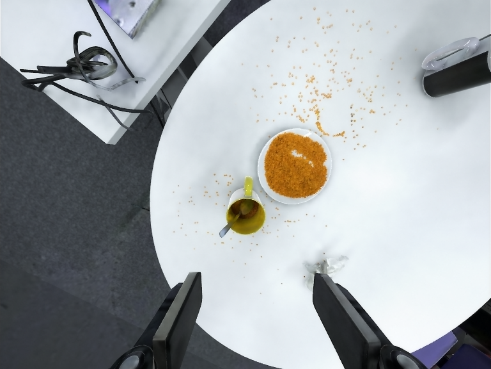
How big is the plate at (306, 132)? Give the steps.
True span ≈ 19.0 cm
Edges: (267, 193), (322, 138)
Span in the image = √((322 − 267)² + (193 − 138)²) = 78 px
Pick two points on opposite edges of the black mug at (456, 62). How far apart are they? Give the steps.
True span ≈ 10.5 cm
Edges: (451, 42), (465, 90)
Span in the image = √((465 − 451)² + (90 − 42)²) = 50 px
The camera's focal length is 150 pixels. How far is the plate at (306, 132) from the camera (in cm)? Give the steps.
Depth = focal length × true span ÷ span in the image = 150 × 19.0 ÷ 78 = 36.5 cm
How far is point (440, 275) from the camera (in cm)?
47.9
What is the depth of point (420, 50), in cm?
34.3
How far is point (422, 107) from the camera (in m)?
0.369
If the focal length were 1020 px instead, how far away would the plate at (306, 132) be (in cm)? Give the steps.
Depth = focal length × true span ÷ span in the image = 1020 × 19.0 ÷ 78 = 248.5 cm
